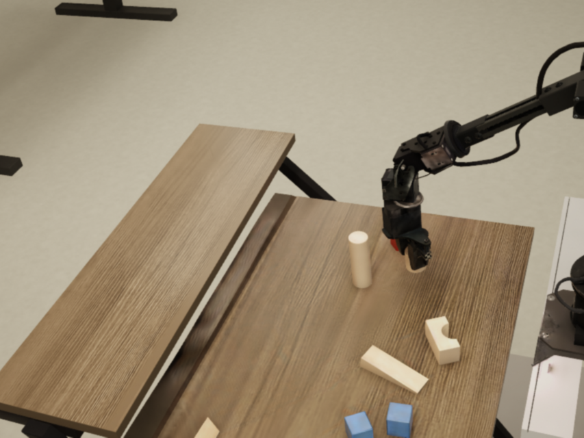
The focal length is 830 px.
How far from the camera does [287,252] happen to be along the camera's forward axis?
4.435 feet

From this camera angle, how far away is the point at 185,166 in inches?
52.88

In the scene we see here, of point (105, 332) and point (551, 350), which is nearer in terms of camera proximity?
point (105, 332)

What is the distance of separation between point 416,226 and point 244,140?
14.81 inches

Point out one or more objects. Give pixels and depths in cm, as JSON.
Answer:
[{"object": "tall natural wood cylinder", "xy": [361, 237], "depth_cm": 122.3}, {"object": "natural wood arch block", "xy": [439, 340], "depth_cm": 112.8}]

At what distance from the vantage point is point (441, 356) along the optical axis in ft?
3.675

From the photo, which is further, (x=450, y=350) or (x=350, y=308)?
(x=350, y=308)

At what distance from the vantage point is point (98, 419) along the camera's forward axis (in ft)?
3.092

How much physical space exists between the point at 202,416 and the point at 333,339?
21.8cm

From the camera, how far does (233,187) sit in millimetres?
1284

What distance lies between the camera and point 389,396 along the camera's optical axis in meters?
1.097

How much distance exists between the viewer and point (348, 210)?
1426 mm

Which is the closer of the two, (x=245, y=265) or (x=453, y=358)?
(x=453, y=358)

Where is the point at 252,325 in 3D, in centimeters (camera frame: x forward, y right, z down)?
(122.7, -5.8, 15.7)

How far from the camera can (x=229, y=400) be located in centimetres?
111.8

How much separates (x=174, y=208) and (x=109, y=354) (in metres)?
0.300

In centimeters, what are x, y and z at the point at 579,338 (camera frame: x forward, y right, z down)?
(112.3, 38.6, 16.0)

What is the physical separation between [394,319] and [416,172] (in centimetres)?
23.8
